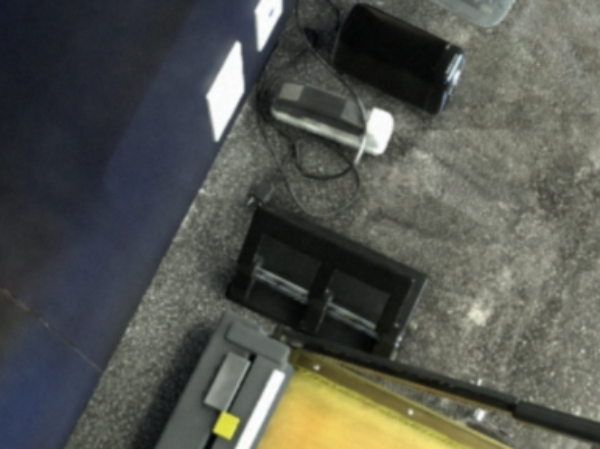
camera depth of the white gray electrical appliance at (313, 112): 4.7 ft
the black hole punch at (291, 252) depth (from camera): 4.6 ft
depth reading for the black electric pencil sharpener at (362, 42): 4.6 ft
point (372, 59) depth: 4.7 ft
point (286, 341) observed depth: 4.4 ft
